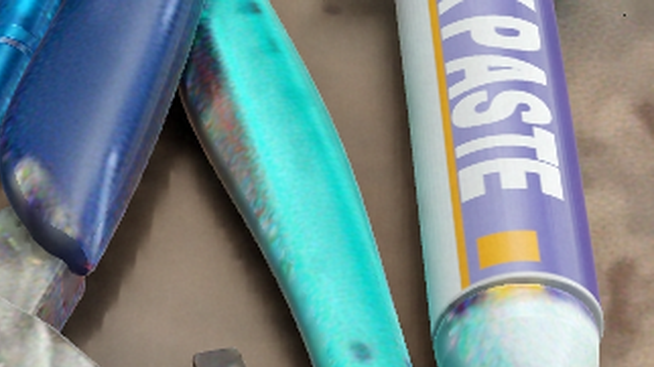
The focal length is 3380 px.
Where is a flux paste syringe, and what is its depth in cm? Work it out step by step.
Pixel: (464, 90)
Edges: (427, 289), (594, 271)
Size in the image = √((594 − 427)² + (289 − 271)²) = 168 px
True size ≈ 1.8 cm
Distance = focal length × true size ÷ size in the image = 3380 × 1.8 ÷ 168 = 36.2 cm
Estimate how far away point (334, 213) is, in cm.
37.7
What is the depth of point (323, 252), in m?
0.373
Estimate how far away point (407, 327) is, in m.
0.379
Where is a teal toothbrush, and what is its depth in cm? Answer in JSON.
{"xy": [313, 250], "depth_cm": 37.4}
